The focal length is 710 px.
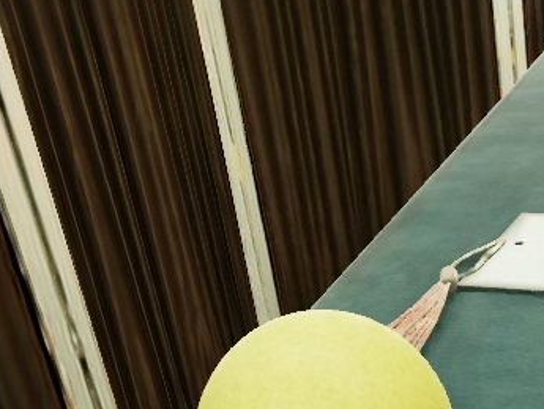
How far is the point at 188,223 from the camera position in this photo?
101.4 cm

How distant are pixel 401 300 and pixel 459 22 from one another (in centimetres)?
117.2

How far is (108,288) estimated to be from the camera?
2.522 feet

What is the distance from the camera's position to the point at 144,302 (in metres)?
0.85

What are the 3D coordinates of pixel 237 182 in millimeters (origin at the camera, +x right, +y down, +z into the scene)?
(-60, -37, 1222)

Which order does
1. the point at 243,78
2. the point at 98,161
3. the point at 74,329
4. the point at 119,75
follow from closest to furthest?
the point at 74,329 < the point at 98,161 < the point at 119,75 < the point at 243,78

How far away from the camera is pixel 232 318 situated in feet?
3.80

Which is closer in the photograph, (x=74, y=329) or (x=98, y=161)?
(x=74, y=329)

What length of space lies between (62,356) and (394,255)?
0.47m

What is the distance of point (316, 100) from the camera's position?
126.1 centimetres

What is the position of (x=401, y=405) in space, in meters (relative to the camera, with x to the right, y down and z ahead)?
(0.023, 0.035, 0.124)

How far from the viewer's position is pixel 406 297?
25.6 cm

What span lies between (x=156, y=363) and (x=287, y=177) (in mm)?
506

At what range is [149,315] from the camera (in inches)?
33.81

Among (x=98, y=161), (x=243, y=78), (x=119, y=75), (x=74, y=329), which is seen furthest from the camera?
(x=243, y=78)

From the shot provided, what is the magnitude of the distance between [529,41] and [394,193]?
387mm

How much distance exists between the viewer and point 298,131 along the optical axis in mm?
1261

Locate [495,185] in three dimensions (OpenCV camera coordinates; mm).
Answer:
(110, -9, 351)

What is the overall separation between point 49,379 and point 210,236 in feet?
1.48

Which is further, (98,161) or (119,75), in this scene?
(119,75)

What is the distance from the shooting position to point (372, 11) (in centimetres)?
126.1

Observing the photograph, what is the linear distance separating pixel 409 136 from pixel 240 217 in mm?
361
